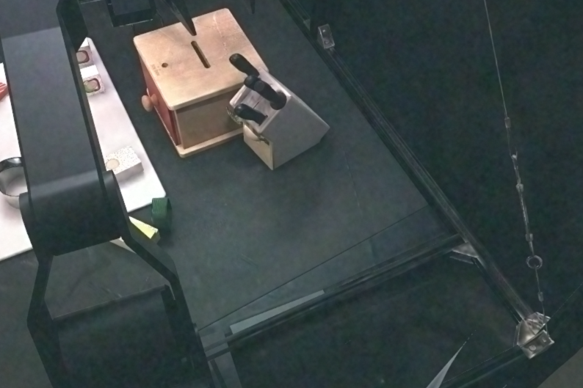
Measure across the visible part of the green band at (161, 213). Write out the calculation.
Physical size ≈ 4.8 cm
Edges: (161, 197), (161, 232)
Size in pixels = 232 - 197 = 35 px
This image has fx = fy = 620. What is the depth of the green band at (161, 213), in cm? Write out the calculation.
Distance from the camera = focal length * physical size / size in pixels = 620 * 4.8 / 35 = 85.0 cm
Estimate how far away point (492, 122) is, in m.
0.716
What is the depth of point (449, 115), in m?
0.790
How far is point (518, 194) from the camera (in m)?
0.725
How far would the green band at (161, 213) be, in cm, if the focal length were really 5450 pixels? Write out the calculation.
Distance from the camera = focal length * physical size / size in pixels = 5450 * 4.8 / 35 = 747.4 cm
